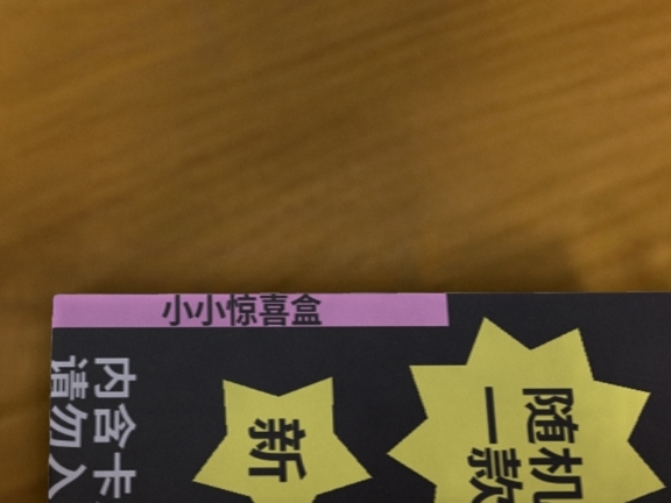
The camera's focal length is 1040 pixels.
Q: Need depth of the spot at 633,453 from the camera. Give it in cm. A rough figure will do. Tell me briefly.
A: The camera sees the spot at 633,453 at a depth of 8 centimetres.
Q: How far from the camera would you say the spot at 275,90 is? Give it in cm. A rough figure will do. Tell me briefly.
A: From the viewpoint of this photo, the spot at 275,90 is 11 centimetres away.
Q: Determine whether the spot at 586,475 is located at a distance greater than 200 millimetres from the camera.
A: no
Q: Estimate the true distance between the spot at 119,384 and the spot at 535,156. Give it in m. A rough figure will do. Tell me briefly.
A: The estimated distance from the spot at 535,156 to the spot at 119,384 is 0.05 metres.
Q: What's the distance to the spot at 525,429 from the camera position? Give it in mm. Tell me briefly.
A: The spot at 525,429 sits 76 millimetres from the camera.
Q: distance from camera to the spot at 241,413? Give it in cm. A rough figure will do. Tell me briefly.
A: The camera is separated from the spot at 241,413 by 8 centimetres.
